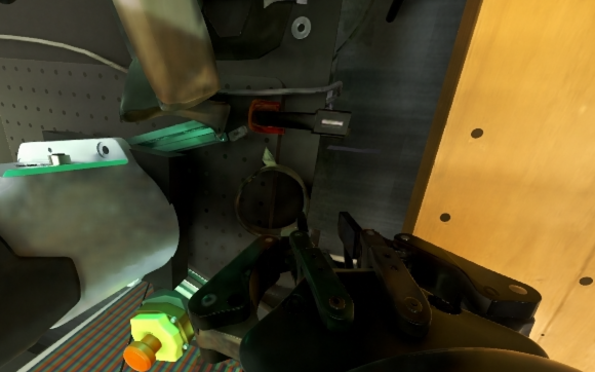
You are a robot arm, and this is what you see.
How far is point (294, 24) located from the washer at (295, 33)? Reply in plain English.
About 8 mm apart.

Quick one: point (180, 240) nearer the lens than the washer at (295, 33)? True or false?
False.

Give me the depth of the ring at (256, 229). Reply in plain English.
The camera is 226 mm from the ring at (256, 229).

